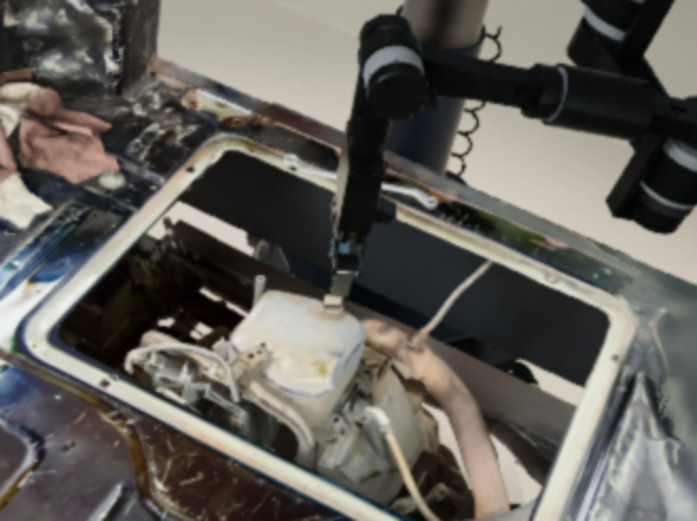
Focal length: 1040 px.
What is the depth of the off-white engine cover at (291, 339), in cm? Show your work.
Physical size ≈ 17.2 cm
Edges: (252, 309), (353, 387)
Size in the image = √((353 - 252)² + (387 - 309)²) = 128 px
Depth = focal length · physical size / size in the image = 1040 · 17.2 / 128 = 139.8 cm
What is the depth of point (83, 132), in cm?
144.8
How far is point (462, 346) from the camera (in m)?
2.232
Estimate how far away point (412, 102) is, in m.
1.026
